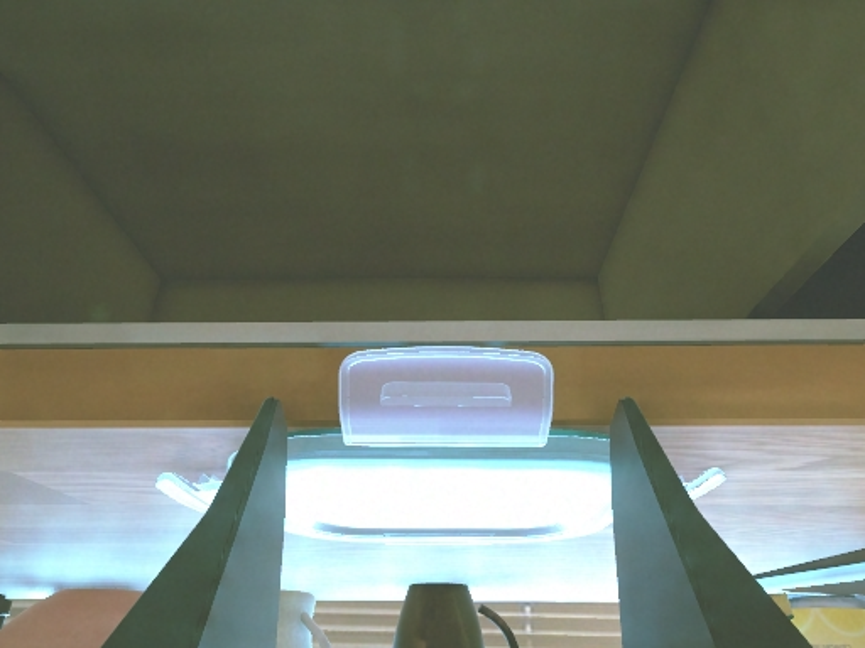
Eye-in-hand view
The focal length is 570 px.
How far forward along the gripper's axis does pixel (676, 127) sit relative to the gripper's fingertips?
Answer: about 19.1 cm
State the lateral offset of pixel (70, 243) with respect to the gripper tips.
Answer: 21.2 cm left
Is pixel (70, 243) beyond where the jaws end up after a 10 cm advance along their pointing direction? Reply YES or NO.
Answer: YES
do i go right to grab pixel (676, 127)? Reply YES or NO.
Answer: YES
